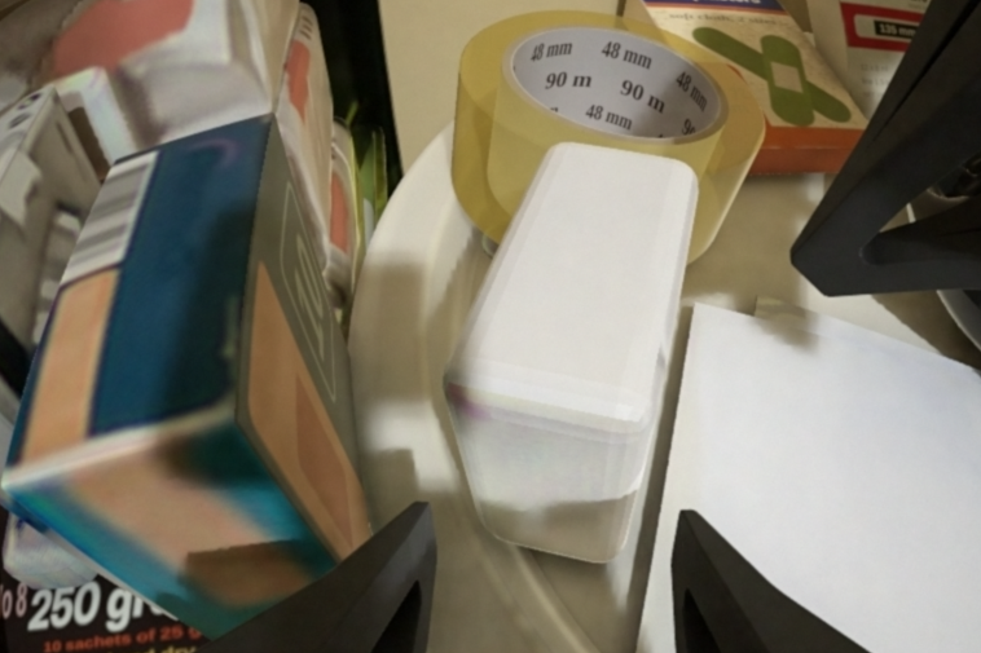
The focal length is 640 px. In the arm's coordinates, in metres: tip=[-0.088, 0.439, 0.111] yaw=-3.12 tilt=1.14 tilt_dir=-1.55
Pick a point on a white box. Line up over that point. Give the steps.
White box: at (563, 316)
Spot straight below the gripper: (553, 603)
Error right in the image ≈ 0.001 m
Error up in the image ≈ 0.031 m
Image right, in the arm's axes = (cos(yaw), sin(yaw)) = (cos(-3.12), sin(-3.12)) = (-1.000, -0.022)
Image up, in the arm's axes = (-sin(yaw), cos(yaw)) = (0.022, -1.000)
Move = error right * image right + error up * image up = 0.001 * (-1.000, -0.022) + 0.031 * (0.022, -1.000) = (0.000, -0.031) m
New position = tip + move = (-0.088, 0.439) + (0.000, -0.031) = (-0.088, 0.408) m
Length of the move = sqrt(0.000^2 + (-0.031)^2) = 0.031 m
Lined up before the move (within 0.02 m)? 0.031 >= 0.02, so no
